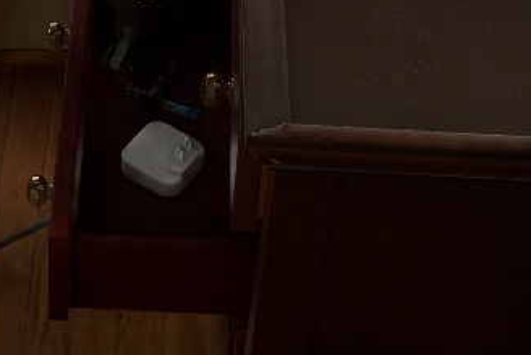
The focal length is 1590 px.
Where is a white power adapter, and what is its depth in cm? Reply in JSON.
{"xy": [156, 162], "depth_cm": 135.5}
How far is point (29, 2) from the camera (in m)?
1.952
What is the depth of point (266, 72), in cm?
107.7
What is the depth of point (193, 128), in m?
1.414
